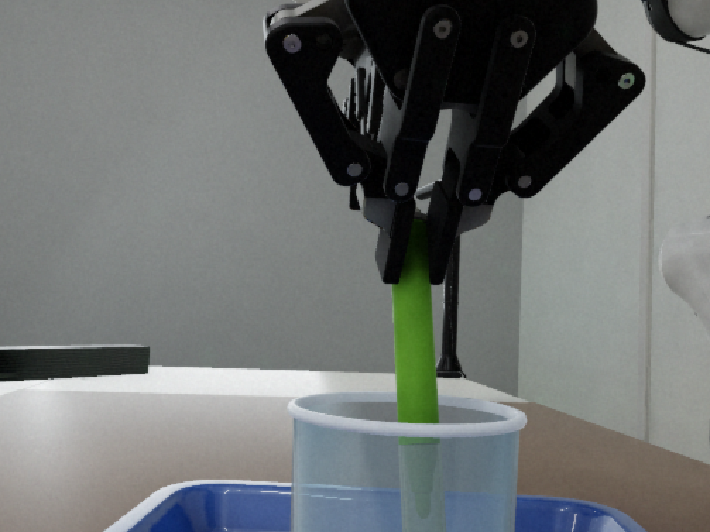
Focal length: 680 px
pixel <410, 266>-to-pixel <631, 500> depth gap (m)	0.239
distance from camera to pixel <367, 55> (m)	0.517
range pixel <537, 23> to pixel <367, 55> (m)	0.315
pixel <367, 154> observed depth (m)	0.238
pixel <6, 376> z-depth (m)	1.090
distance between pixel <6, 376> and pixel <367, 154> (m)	1.045
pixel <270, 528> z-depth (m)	0.384
